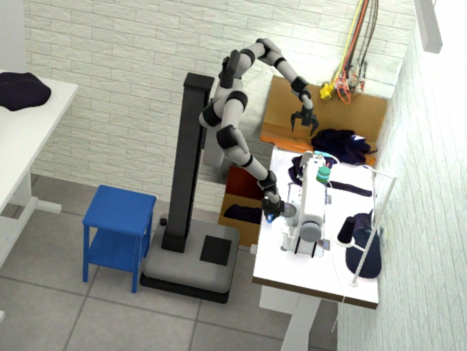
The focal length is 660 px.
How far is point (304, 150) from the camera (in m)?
3.495
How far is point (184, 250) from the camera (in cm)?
359.2
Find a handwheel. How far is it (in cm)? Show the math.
Location: (312, 230)
Opposite edges: (310, 218), (310, 242)
Apparent size = 242 - 218 = 24 px
Actual size: about 10.1 cm
Depth = focal length * actual size / apparent size = 660 * 10.1 / 24 = 277.8 cm
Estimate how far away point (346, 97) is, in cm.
350.9
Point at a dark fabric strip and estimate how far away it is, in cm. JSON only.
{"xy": [337, 186], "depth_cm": 329.0}
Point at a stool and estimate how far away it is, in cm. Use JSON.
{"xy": [111, 218], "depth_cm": 337.2}
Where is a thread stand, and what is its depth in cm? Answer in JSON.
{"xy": [352, 283], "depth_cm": 278.0}
